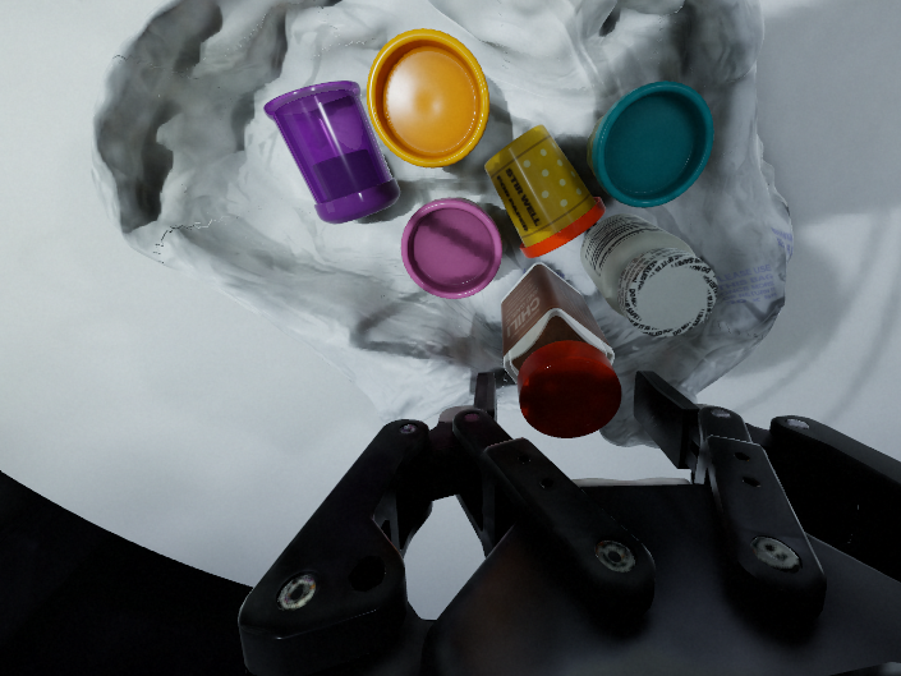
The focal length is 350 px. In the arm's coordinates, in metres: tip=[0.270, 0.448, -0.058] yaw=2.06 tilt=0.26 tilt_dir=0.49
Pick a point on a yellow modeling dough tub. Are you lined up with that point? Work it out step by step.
Yellow modeling dough tub: at (545, 183)
Where the gripper would land: (554, 365)
Error right in the picture ≈ -0.004 m
Error up in the picture ≈ 0.082 m
Picture right, in the arm's axes = (cos(yaw), sin(yaw)) = (cos(2.06), sin(2.06)) = (-0.470, 0.883)
Picture up, in the arm's axes = (-sin(yaw), cos(yaw)) = (-0.883, -0.470)
Move = error right × picture right + error up × picture up = -0.004 × (-0.470, 0.883) + 0.082 × (-0.883, -0.470) = (-0.071, -0.042) m
Target = tip + move = (0.270, 0.448) + (-0.071, -0.042) = (0.199, 0.406) m
Length of the move = √((-0.071)² + (-0.042)²) = 0.082 m
Lined up (within 0.02 m)? 0.082 ≥ 0.02, so no
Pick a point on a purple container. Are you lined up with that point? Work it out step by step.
Purple container: at (309, 123)
Where the gripper would land: (554, 365)
Error right in the picture ≈ -0.112 m
Error up in the picture ≈ 0.108 m
Picture right, in the arm's axes = (cos(yaw), sin(yaw)) = (cos(2.06), sin(2.06)) = (-0.470, 0.883)
Picture up, in the arm's axes = (-sin(yaw), cos(yaw)) = (-0.883, -0.470)
Move = error right × picture right + error up × picture up = -0.112 × (-0.470, 0.883) + 0.108 × (-0.883, -0.470) = (-0.043, -0.150) m
Target = tip + move = (0.270, 0.448) + (-0.043, -0.150) = (0.227, 0.298) m
Length of the move = √((-0.043)² + (-0.150)²) = 0.156 m
Lined up (within 0.02 m)? 0.156 ≥ 0.02, so no
